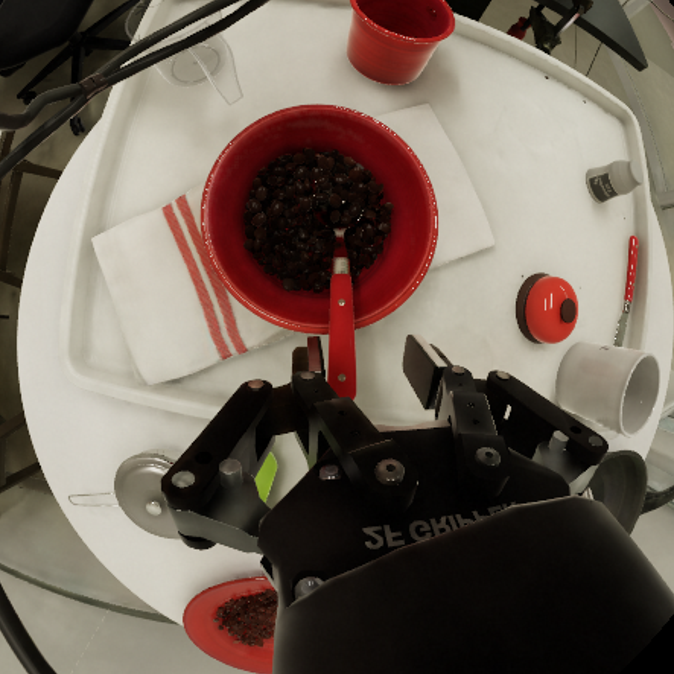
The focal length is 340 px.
Relative to the camera, the red mug near <408, 25> sits at a depth of 23cm.
A string stretched from the red-handled utensil near <341, 294> to the surface at <621, 215> would measure 40cm.
The red bowl near <390, 165> lies at roughly 23cm from the camera.
In this photo, of the surface at <365, 260> and the red-handled utensil near <341, 294>, the one closer to the camera is the red-handled utensil near <341, 294>.
The range from the camera to the white mug near <616, 393> is 23cm.
The straight-line distance between the red bowl near <390, 165> and the white mug near <616, 393> is 28cm.
